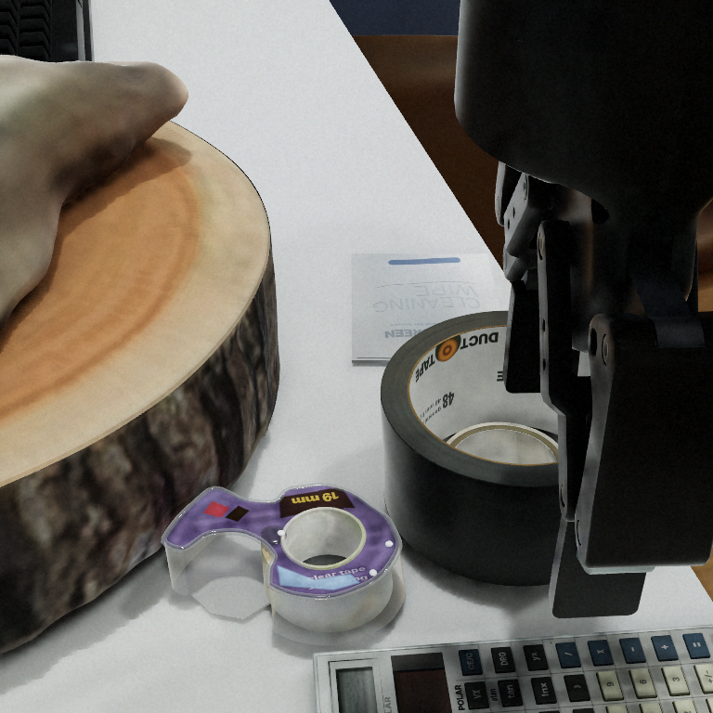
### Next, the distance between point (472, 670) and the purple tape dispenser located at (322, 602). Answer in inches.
2.1 inches

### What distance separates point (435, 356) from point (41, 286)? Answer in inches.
5.9 inches

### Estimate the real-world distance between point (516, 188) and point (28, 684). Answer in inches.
9.0 inches

